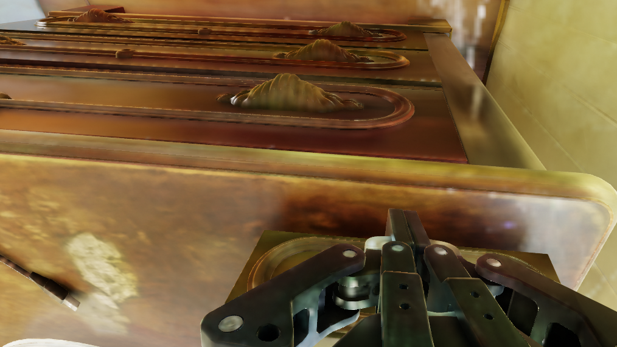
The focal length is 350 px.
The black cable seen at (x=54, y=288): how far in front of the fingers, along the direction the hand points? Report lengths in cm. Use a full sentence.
Along where the gripper points, the separation between its tips and the black cable seen at (x=54, y=288) is 9.6 centimetres.
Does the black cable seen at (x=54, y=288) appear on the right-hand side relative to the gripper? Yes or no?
No
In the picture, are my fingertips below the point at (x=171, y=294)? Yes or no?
No.
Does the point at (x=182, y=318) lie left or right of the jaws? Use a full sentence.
Relative to the end effector, the point at (x=182, y=318) falls on the left.
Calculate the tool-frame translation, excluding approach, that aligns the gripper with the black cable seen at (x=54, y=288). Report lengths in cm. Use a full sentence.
In the tool frame, pointing the fingers straight at the black cable seen at (x=54, y=288) calls for a shift of 28.4 centimetres to the left and 10.7 centimetres down.
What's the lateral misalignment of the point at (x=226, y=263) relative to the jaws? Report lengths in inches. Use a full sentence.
The left/right gap between the gripper fingers and the point at (x=226, y=263) measures 4.8 inches to the left.
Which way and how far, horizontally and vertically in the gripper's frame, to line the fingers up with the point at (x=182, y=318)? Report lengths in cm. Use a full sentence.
To line the gripper up with the point at (x=182, y=318) in its own frame, it should move 18.1 centimetres to the left and 14.2 centimetres down.
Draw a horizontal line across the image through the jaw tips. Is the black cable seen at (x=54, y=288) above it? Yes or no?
No.
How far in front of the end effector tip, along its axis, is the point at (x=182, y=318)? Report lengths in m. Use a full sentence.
Moving straight along its axis, the tool tip reaches the level of the point at (x=182, y=318) after 0.098 metres.
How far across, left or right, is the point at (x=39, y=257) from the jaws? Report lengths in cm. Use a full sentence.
The lateral offset of the point at (x=39, y=257) from the gripper fingertips is 28.9 centimetres to the left.
